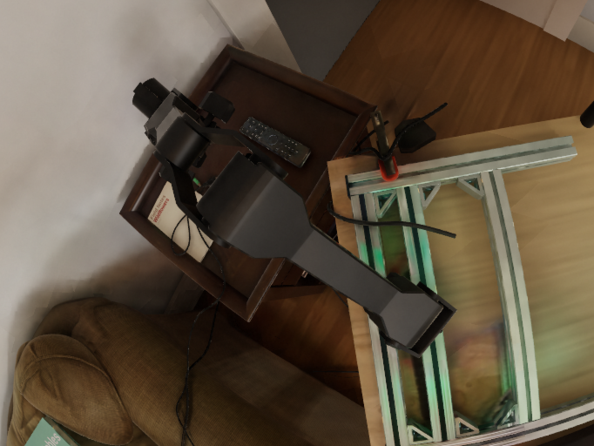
- the spot at (409,437) distance from viewpoint (cm): 51
- the black remote control at (270,139) z distance from camera (cm): 76
- the spot at (138,63) range from camera (cm): 70
- the spot at (285,236) z distance from camera (cm): 31
